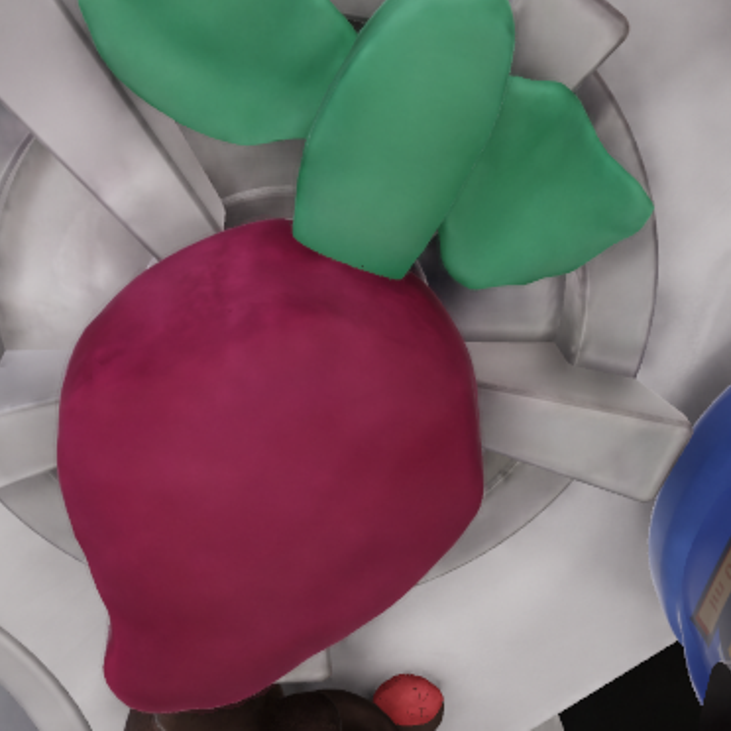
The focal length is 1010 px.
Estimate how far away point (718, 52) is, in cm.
16.6
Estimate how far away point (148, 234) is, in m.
0.151
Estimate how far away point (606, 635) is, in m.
0.225
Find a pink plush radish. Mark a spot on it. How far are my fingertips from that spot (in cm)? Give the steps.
Where the fingertips would meet: at (310, 647), depth ~ 12.3 cm
Pink plush radish: at (301, 498), depth ~ 13.1 cm
Forward = object depth - fingertip depth = 13.1 - 12.3 = 0.8 cm
Right of the fingertips ~ -0.1 cm
Down from the fingertips ~ -1.7 cm
Straight-line distance = sqrt(forward**2 + right**2 + down**2) = sqrt(0.8**2 + (-0.1)**2 + (-1.7)**2) = 1.9 cm
